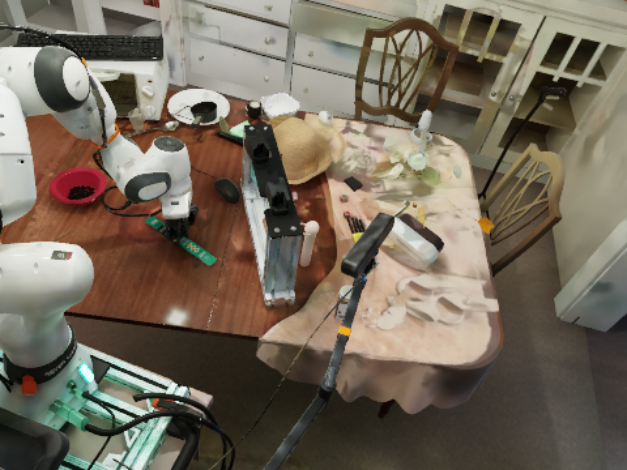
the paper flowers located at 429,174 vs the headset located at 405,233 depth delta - 0.3 meters
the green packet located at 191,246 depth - 1.4 meters
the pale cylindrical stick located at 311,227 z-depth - 1.3 meters
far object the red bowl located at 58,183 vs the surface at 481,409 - the surface at 481,409
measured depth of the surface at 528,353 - 2.3 meters
